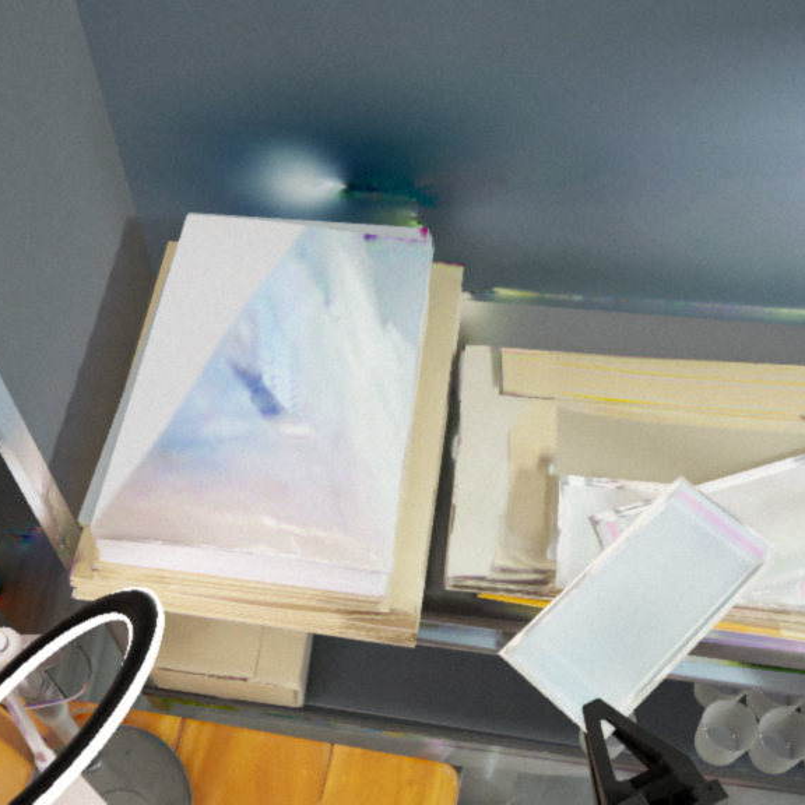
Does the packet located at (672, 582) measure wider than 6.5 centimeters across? yes
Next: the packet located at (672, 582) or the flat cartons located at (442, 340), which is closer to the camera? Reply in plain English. Closer: the packet
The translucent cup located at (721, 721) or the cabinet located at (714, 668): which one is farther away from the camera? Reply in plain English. I'd go with the translucent cup.
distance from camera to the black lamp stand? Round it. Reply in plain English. It's about 124 centimeters away.
